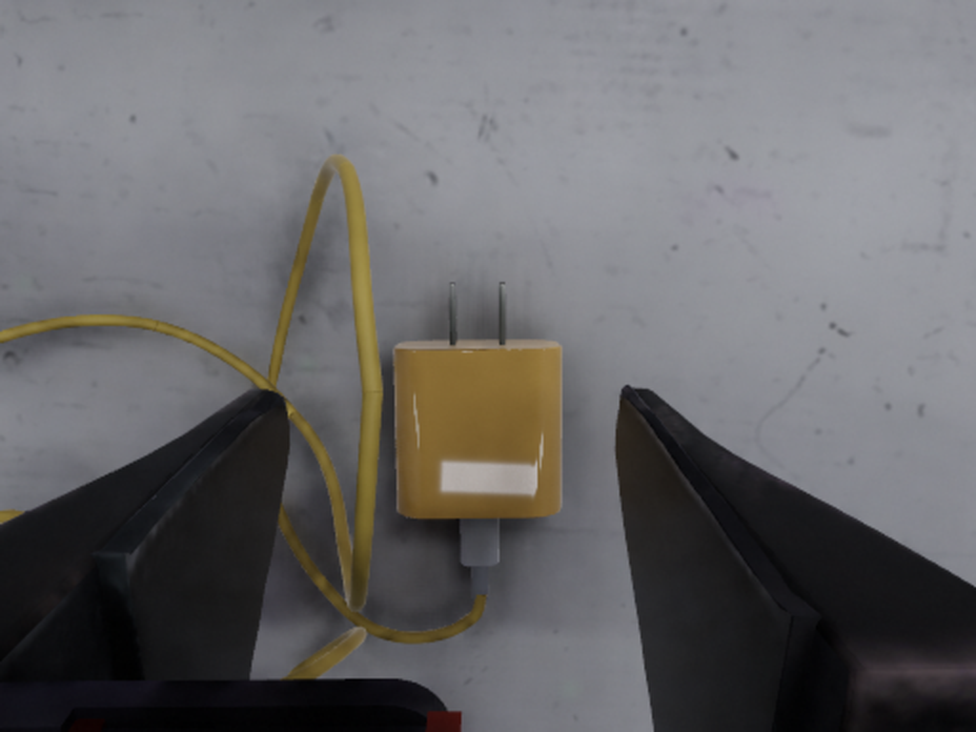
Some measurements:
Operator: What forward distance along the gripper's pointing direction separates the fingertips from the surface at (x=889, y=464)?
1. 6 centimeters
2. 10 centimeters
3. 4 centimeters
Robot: 1. 6 centimeters
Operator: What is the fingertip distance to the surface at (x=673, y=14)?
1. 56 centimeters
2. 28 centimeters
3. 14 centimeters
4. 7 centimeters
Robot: 3. 14 centimeters
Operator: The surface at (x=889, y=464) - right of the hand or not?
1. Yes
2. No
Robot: 1. Yes
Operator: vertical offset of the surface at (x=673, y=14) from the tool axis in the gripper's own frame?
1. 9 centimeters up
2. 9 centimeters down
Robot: 1. 9 centimeters up
